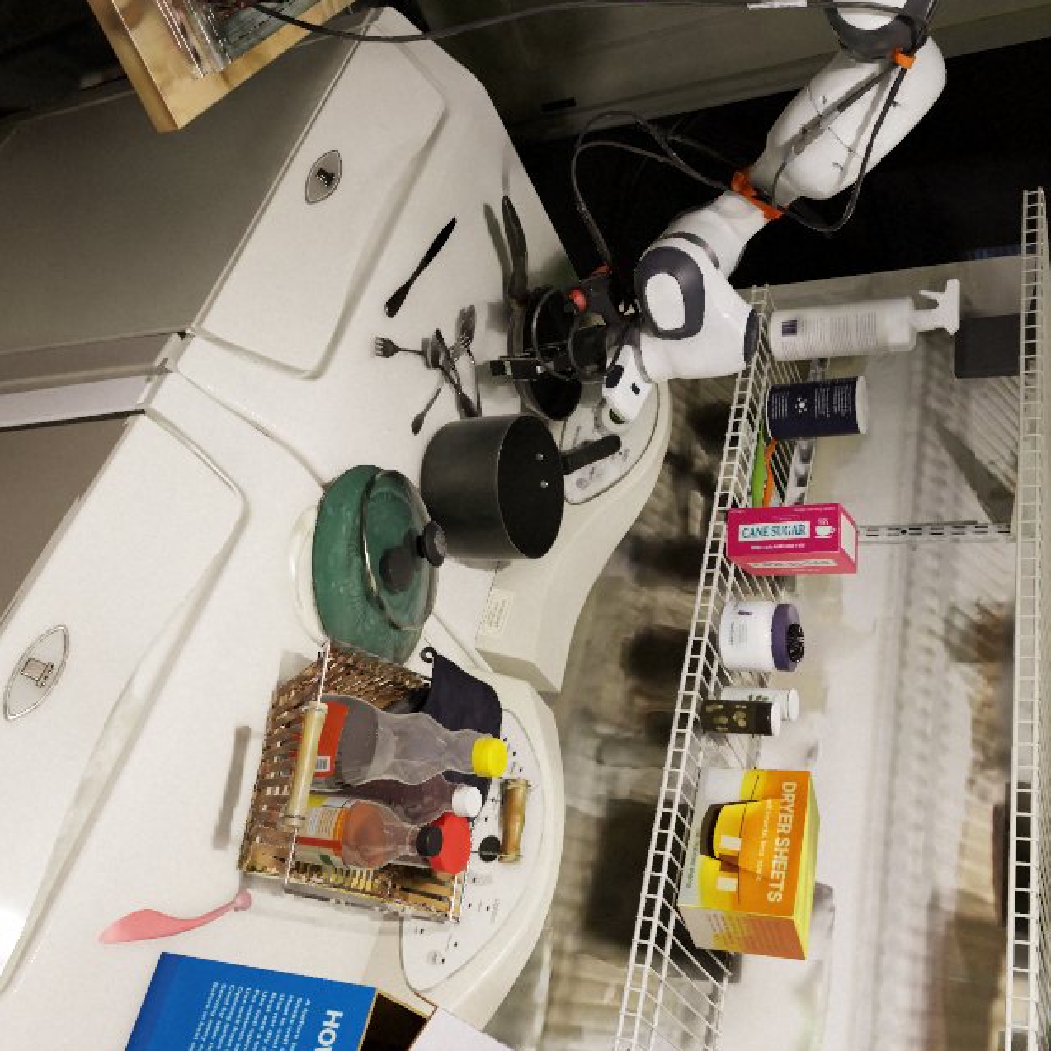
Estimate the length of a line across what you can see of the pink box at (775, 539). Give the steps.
True span ≈ 18.0 cm
Edges: (726, 541), (857, 538)
Span in pixels = √((857 − 726)² + (541 − 538)²) = 131 px
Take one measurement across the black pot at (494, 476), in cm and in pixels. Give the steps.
True span ≈ 19.1 cm
Edges: (520, 414), (520, 558)
Span in pixels = 558 − 414 = 144 px
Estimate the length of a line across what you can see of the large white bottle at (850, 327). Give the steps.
True span ≈ 21.2 cm
Edges: (767, 335), (915, 322)
Span in pixels = √((915 − 767)² + (335 − 322)²) = 149 px
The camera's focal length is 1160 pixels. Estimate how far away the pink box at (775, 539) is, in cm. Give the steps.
Distance from the camera = focal length × true span / span in pixels = 1160 × 18.0 / 131 = 159.4 cm
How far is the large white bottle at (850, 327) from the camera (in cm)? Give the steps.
Distance from the camera = focal length × true span / span in pixels = 1160 × 21.2 / 149 = 165.0 cm
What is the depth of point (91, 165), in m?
1.621
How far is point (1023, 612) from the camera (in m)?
1.646
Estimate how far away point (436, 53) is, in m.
1.588
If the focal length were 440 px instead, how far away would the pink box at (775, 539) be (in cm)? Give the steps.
Distance from the camera = focal length × true span / span in pixels = 440 × 18.0 / 131 = 60.5 cm
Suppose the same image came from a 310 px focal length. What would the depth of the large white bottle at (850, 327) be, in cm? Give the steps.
Distance from the camera = focal length × true span / span in pixels = 310 × 21.2 / 149 = 44.1 cm
